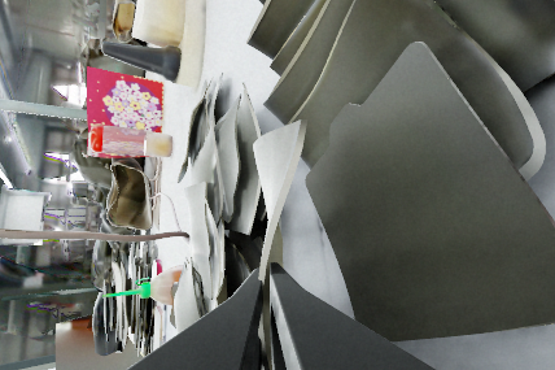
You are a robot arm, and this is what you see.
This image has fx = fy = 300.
Question: Is the pointing axis of your fingers within 5 centimeters of the curved gray panel seen at (x=428, y=188)? True or false?
Answer: false

Question: How much distance separates the camera from the curved gray panel seen at (x=428, y=188) in centimeters? Number only.
Answer: 14.1

